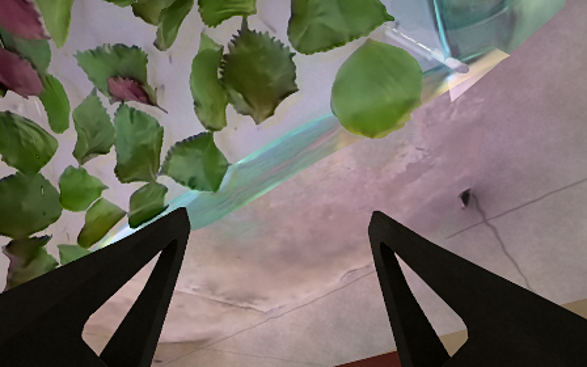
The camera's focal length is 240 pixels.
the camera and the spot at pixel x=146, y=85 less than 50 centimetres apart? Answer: Yes
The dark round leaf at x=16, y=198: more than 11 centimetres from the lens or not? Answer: Yes
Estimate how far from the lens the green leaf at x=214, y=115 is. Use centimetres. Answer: 20.6
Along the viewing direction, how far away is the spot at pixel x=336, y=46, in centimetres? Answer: 17.0
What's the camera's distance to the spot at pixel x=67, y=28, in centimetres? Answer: 22.6
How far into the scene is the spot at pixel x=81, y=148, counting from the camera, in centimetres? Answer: 26.6
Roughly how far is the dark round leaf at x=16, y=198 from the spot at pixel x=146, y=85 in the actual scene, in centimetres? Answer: 22.0
